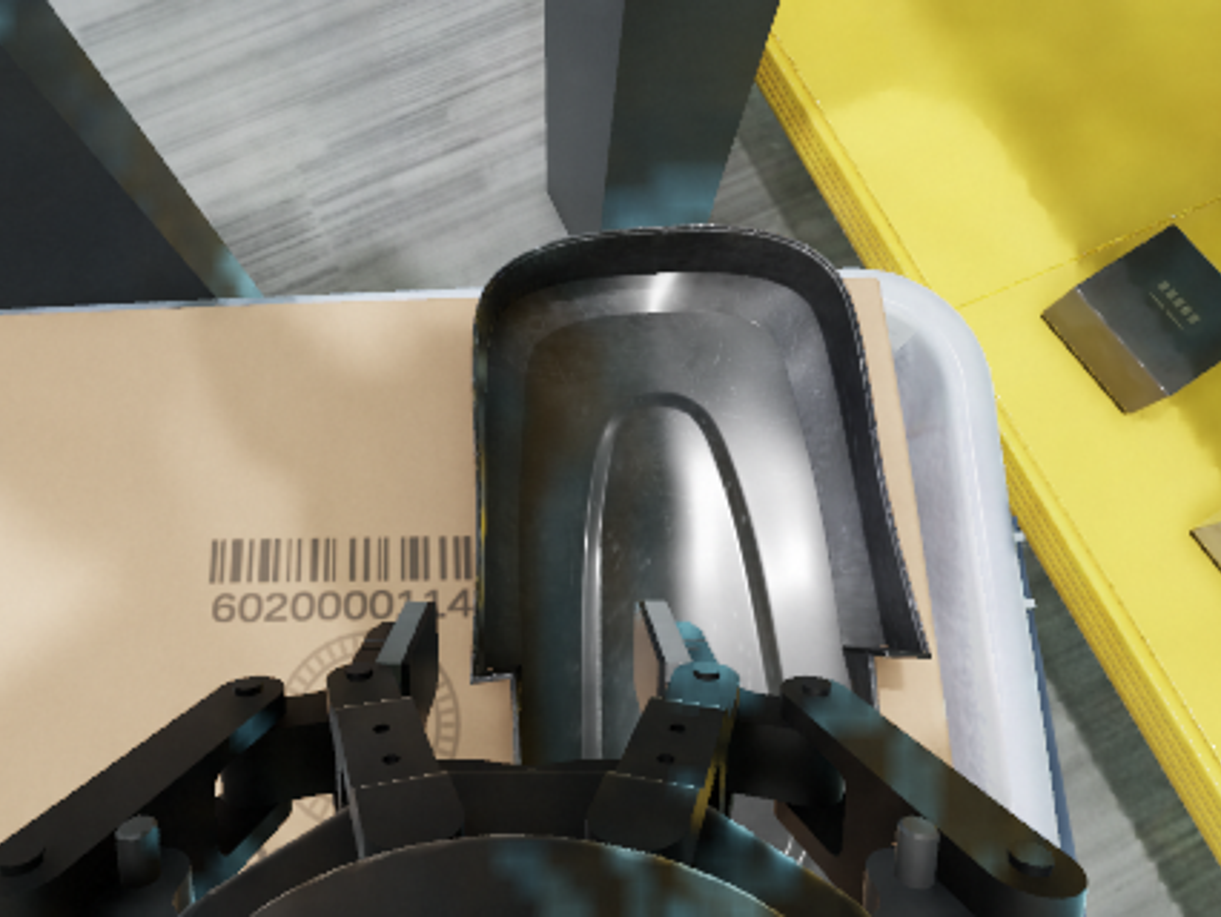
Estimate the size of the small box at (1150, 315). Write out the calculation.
Physical size ≈ 11.4 cm
Opposite edges: (1113, 260), (1195, 381)
Size in pixels = √((1195 − 1113)² + (381 − 260)²) = 146 px
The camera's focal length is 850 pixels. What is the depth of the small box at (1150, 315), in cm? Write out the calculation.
Depth = focal length × physical size ÷ size in pixels = 850 × 11.4 ÷ 146 = 66.4 cm
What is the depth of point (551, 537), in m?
0.32
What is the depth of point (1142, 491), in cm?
69.8
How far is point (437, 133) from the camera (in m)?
1.06
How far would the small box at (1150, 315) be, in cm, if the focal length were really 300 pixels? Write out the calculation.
Depth = focal length × physical size ÷ size in pixels = 300 × 11.4 ÷ 146 = 23.4 cm
